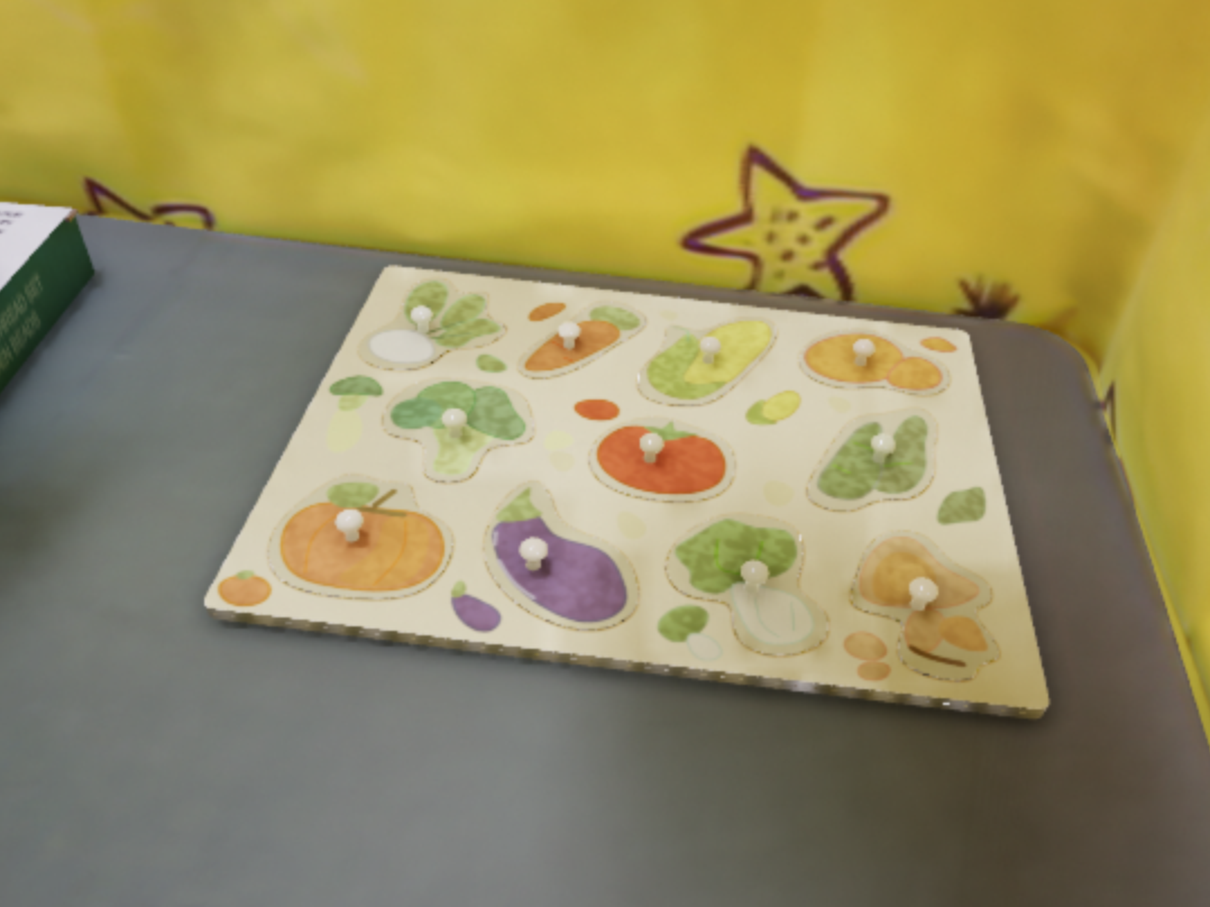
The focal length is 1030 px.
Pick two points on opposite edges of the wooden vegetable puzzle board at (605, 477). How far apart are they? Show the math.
Physical size ~ 29.6 cm
Opposite edges: (290, 440), (1009, 526)
Size in the image = sqrt((1009 - 290)**2 + (526 - 440)**2) = 724 px
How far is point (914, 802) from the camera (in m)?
0.329
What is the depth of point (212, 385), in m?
0.459
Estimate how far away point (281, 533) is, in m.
0.386
